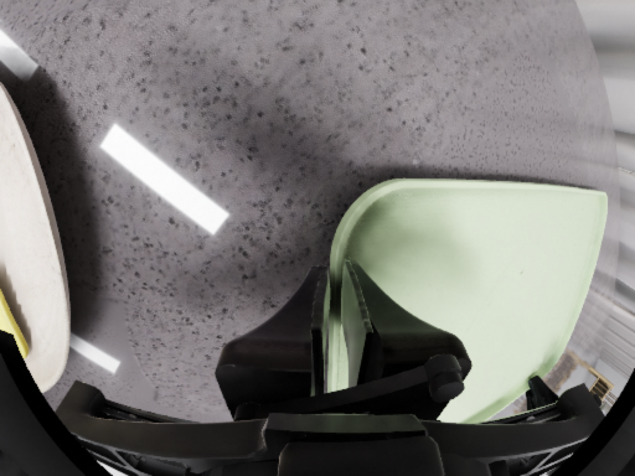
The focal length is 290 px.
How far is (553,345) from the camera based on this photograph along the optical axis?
0.289 meters

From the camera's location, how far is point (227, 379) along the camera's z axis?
55 millimetres

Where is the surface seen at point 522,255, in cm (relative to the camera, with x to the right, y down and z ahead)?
(16.1, 1.4, 18.5)

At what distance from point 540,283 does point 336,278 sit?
8.77 inches

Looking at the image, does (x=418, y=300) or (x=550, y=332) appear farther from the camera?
(x=550, y=332)

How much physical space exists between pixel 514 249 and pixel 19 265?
0.314m

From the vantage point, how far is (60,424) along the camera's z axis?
0.008 meters

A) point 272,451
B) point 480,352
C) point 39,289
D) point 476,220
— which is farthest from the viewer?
point 480,352

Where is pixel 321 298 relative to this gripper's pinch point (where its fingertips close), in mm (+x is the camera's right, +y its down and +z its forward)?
(-7, -4, -33)

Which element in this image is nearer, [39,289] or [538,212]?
[39,289]

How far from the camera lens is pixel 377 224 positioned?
13.3 centimetres

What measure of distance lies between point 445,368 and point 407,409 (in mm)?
26

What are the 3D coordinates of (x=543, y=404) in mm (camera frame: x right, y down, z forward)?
(282, 208, 235)

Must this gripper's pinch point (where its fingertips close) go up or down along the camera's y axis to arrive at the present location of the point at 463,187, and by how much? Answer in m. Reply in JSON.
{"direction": "up", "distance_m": 0.049}

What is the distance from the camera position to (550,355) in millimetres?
297

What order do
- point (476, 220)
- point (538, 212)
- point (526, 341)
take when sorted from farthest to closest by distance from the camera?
1. point (526, 341)
2. point (538, 212)
3. point (476, 220)

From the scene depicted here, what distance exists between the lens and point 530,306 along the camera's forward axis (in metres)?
0.216

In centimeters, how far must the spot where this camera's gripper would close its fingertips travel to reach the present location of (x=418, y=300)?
6.0

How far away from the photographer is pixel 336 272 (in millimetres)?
118

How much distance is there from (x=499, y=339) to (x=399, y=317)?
0.210 m

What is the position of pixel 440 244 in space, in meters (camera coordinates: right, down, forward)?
(0.069, 0.004, 0.150)

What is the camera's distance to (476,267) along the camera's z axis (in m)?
0.167

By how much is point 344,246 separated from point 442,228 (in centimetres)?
6.6

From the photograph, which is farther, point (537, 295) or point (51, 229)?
point (537, 295)

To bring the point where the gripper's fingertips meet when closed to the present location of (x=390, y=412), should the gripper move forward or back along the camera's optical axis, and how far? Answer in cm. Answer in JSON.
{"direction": "back", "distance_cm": 6.7}

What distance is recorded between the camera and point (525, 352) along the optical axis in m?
0.248

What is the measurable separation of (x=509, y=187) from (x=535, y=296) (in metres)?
0.148
